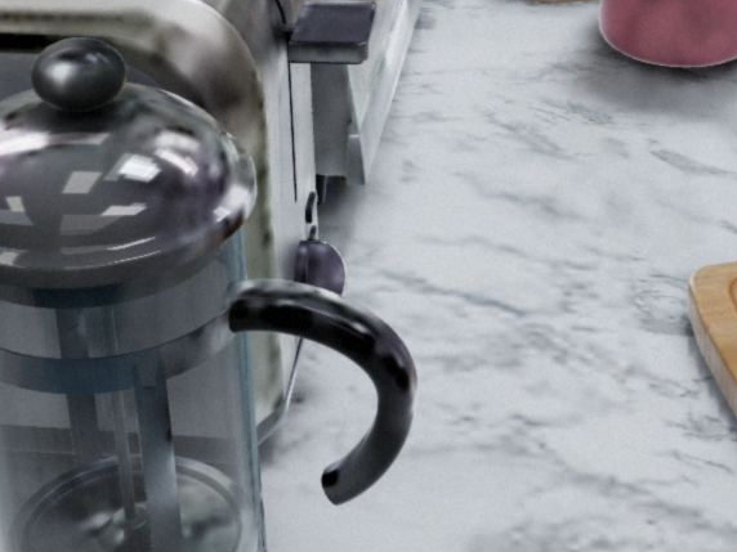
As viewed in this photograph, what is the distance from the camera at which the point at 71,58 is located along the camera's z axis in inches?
17.20

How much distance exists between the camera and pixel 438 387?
660 millimetres

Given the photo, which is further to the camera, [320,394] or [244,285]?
[320,394]

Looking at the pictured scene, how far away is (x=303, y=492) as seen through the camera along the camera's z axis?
23.74 inches

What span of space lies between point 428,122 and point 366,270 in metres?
0.16

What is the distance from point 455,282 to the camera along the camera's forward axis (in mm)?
732

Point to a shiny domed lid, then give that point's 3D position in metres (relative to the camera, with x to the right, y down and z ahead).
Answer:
[77, 218], at (-0.080, -0.016, 0.424)

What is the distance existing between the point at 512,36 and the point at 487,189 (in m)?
0.20

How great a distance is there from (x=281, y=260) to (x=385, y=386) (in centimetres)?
13.5

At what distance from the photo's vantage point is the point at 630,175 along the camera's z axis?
819 mm

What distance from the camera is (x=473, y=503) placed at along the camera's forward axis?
1.957ft

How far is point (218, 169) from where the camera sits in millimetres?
450

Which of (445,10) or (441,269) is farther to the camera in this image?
(445,10)

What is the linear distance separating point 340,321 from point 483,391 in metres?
0.20

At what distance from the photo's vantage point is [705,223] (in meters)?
0.78

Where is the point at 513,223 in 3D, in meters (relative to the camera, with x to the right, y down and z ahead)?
(0.072, -0.026, 0.778)

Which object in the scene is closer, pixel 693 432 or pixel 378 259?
pixel 693 432

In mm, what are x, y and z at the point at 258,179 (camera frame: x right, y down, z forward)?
(-39, -34, 553)
